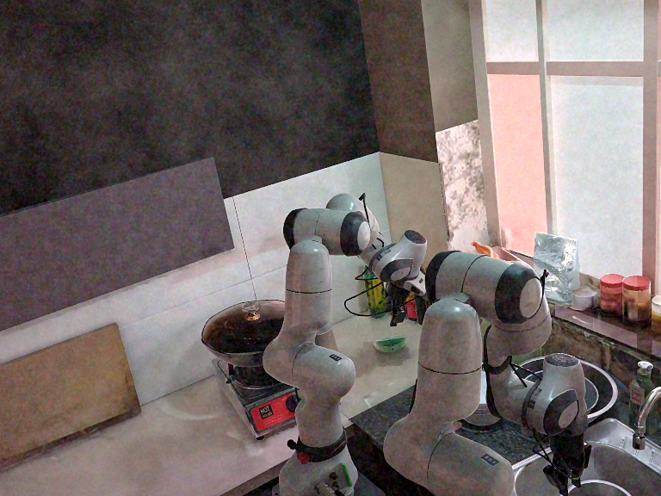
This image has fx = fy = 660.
1. Estimate the depth separation of the red-lidded jar near column 632, row 312 relative to the metal tap near column 647, row 403. Measure in feet. Just the number.
1.4
2. Tell me how far into the scene the brown cutting board near column 37, row 405 sits, measured from the camera. Measure in feet. Just the number.
6.6
3. Estimate depth: the wok near column 240, row 360. Measure in feet. Just the number.
6.5
4. Find the depth of the spot at column 326, row 356. Measure in feet. Just the number.
4.9
